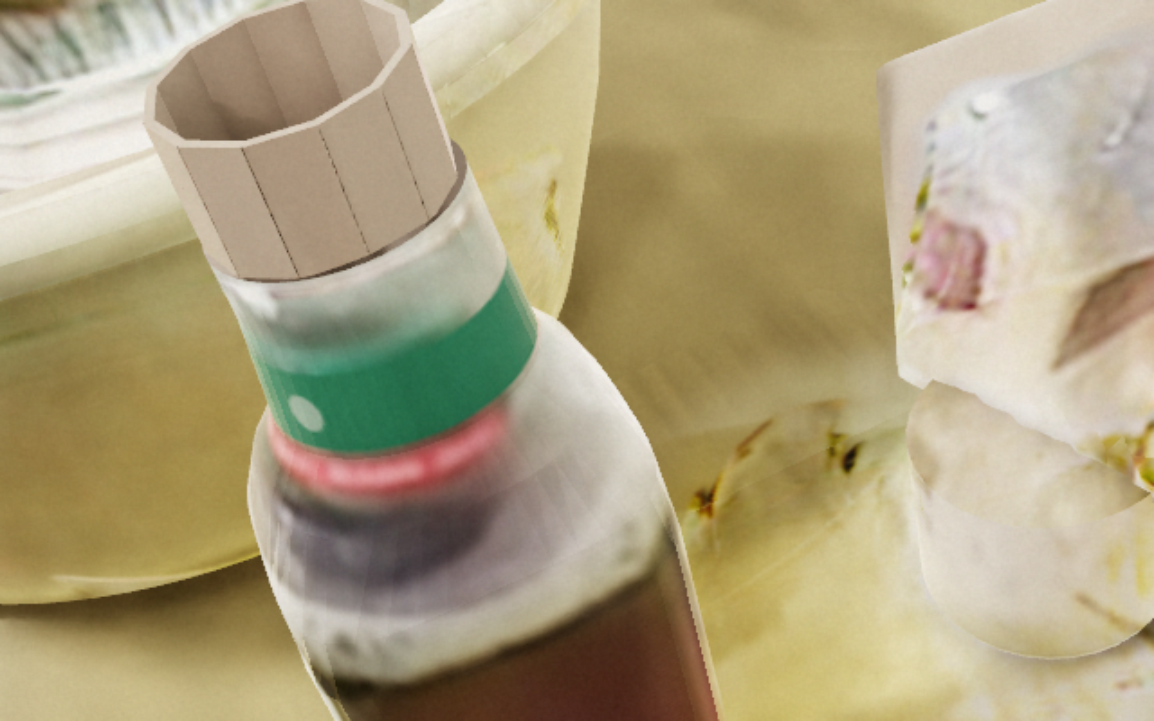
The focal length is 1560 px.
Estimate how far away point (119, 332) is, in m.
0.326
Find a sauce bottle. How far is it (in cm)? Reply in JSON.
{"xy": [354, 208], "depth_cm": 18.6}
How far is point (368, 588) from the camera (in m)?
0.214
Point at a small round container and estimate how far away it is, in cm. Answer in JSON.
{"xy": [1053, 559], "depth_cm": 31.3}
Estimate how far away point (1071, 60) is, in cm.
35.8
